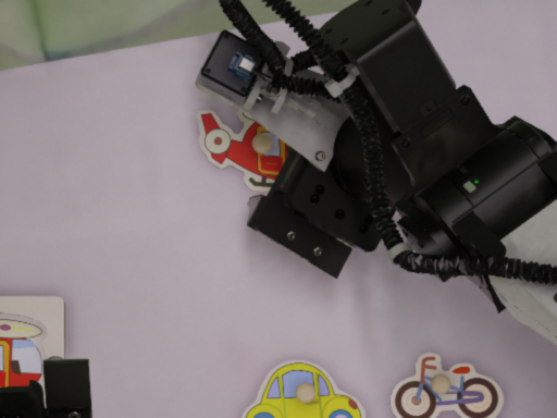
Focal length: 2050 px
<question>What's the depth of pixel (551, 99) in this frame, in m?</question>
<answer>~1.31 m</answer>
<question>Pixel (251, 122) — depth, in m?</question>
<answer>~1.30 m</answer>
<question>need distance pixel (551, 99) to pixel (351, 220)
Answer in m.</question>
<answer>~0.20 m</answer>
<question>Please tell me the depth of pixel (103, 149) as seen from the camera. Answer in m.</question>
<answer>~1.30 m</answer>
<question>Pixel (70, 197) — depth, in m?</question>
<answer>~1.30 m</answer>
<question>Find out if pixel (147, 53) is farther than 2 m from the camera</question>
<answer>no</answer>
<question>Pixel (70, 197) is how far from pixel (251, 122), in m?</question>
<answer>~0.12 m</answer>
